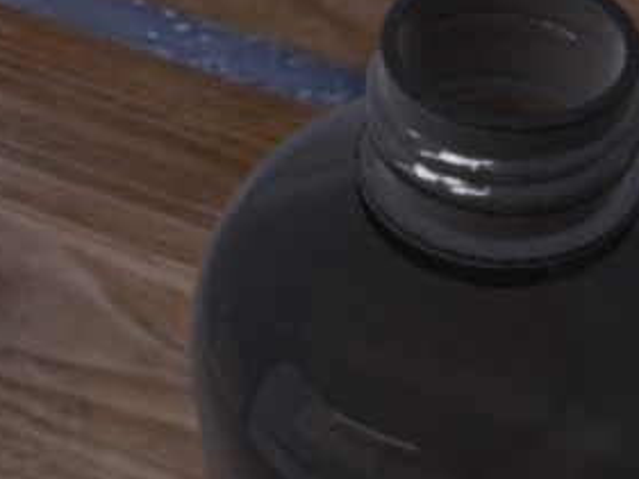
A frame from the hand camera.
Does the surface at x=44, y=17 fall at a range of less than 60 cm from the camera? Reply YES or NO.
YES.
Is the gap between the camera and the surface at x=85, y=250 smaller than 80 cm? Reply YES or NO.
YES.
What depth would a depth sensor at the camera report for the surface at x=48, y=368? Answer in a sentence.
The surface at x=48, y=368 sits 32.0 cm from the camera.
